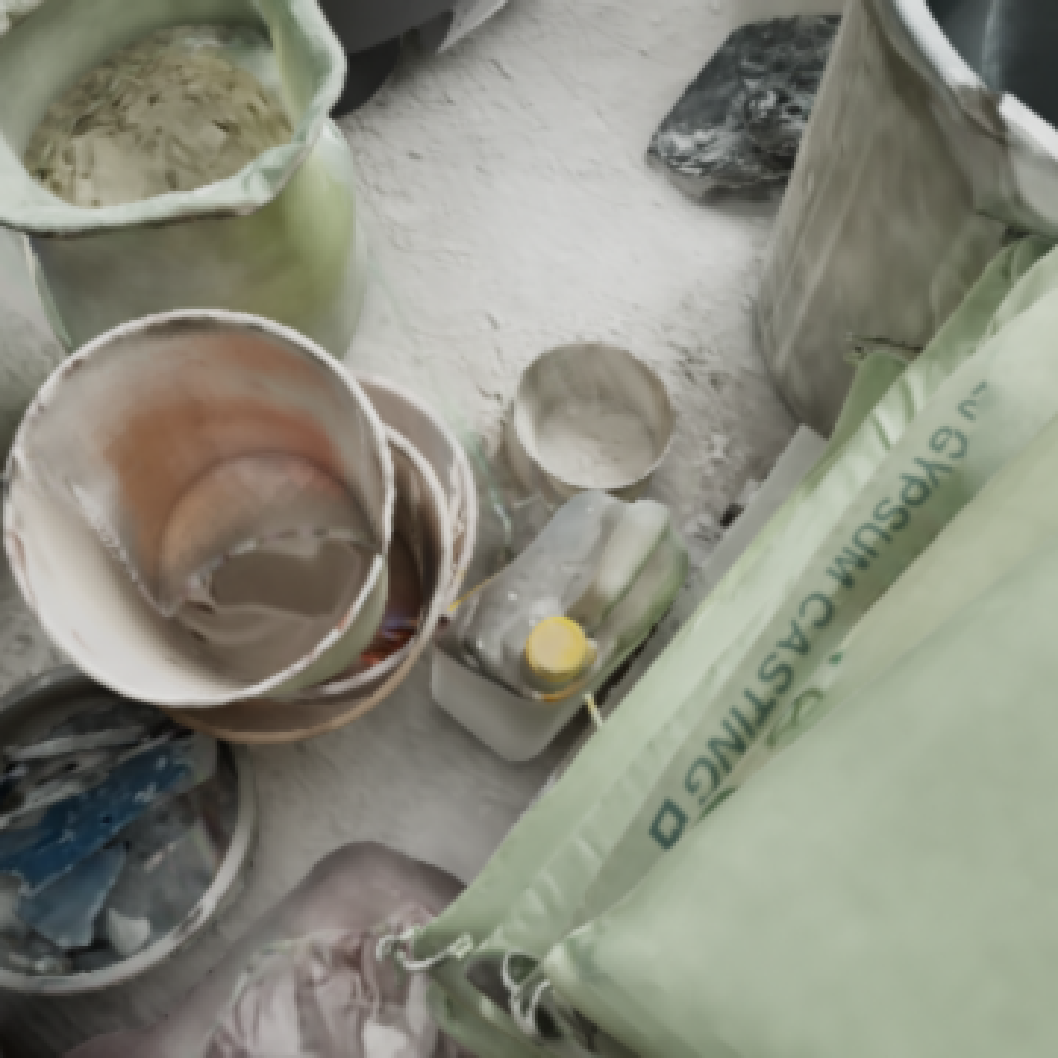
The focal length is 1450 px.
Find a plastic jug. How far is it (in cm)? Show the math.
Position in the image: (583, 548)
Edge pixels: (508, 567), (618, 667)
Size in the image = √((618 − 508)² + (667 − 567)²) = 149 px
Actual size ≈ 11.8 cm
Depth = focal length × actual size / size in the image = 1450 × 11.8 / 149 = 114.8 cm
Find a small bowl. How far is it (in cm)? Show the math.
Position in the image: (598, 412)
Edge pixels: (514, 421), (675, 421)
Size in the image = 675 − 514 = 161 px
Actual size ≈ 15.7 cm
Depth = focal length × actual size / size in the image = 1450 × 15.7 / 161 = 141.4 cm
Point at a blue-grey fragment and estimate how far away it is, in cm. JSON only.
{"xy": [69, 918], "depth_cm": 115.1}
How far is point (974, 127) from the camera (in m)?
0.94
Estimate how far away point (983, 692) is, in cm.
64.8
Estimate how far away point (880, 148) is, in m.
1.09
